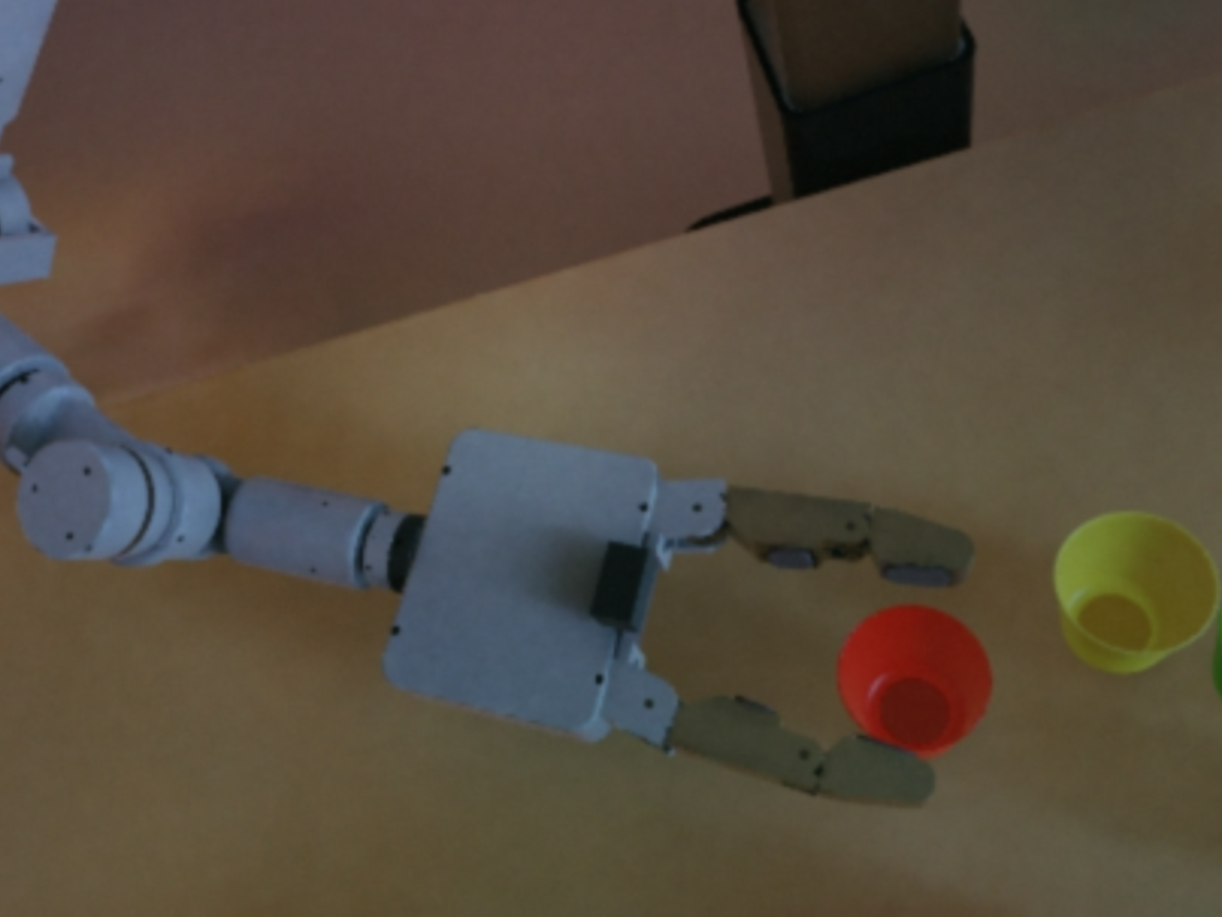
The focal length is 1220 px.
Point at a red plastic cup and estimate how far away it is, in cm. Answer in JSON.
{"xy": [890, 691], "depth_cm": 72.6}
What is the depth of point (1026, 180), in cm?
84.8
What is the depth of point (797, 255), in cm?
87.4
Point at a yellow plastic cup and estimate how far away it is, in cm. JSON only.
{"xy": [1111, 579], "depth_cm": 71.4}
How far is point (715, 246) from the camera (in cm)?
89.7
